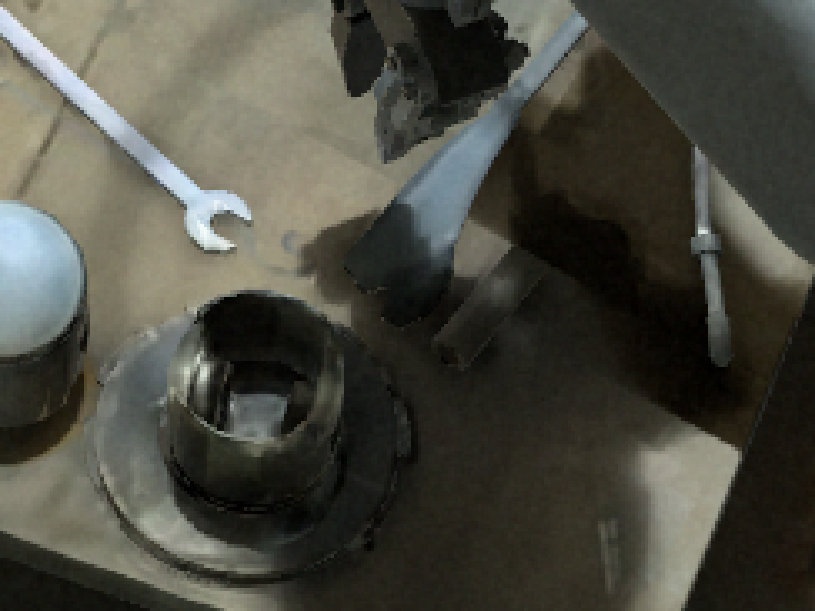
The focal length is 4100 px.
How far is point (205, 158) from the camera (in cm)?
146.0
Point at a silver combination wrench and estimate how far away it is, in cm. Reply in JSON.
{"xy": [65, 85], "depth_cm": 146.5}
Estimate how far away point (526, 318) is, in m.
1.440
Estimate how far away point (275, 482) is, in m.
1.367
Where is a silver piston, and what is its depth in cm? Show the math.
Location: (21, 342)
Edges: (0, 200), (0, 426)
Span in pixels = 426 - 200 = 226 px
True span: about 7.9 cm
Depth = focal length * true span / span in pixels = 4100 * 7.9 / 226 = 143.3 cm
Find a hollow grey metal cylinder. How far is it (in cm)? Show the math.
Location: (228, 442)
Edges: (255, 291), (255, 517)
Span in pixels = 517 - 291 = 226 px
True span: about 7.8 cm
Depth = focal length * true span / span in pixels = 4100 * 7.8 / 226 = 141.5 cm
